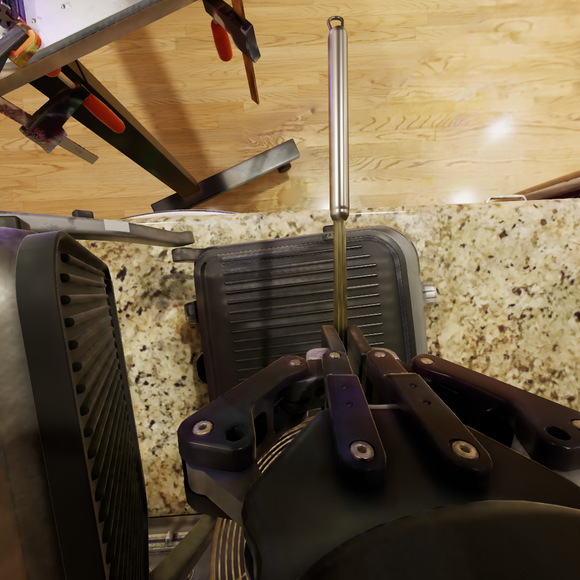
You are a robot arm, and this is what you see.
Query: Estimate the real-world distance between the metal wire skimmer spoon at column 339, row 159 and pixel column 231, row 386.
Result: around 25.2 cm
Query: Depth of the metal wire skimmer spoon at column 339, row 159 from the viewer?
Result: around 16.0 cm
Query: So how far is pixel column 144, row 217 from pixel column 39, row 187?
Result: around 124.9 cm
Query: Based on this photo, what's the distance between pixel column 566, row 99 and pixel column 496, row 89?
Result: around 32.0 cm
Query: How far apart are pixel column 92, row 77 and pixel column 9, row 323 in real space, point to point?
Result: around 61.1 cm
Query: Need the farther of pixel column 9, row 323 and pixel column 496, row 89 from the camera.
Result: pixel column 496, row 89
